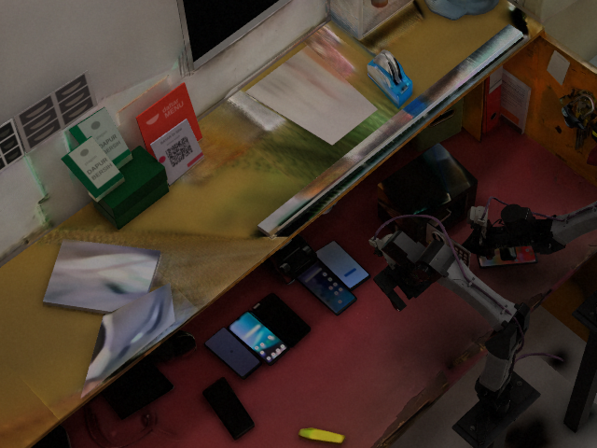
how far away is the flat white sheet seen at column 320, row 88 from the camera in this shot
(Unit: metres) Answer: ~3.30m
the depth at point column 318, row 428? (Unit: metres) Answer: ~3.26m
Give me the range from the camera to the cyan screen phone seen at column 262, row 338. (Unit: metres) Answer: ~3.39m
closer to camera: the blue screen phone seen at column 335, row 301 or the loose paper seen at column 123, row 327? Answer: The loose paper
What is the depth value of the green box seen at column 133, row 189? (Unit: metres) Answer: ~3.04m
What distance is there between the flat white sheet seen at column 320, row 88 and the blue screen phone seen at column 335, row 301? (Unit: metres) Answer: ~0.58m
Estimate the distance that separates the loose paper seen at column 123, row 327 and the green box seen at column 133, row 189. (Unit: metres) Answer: ~0.34m
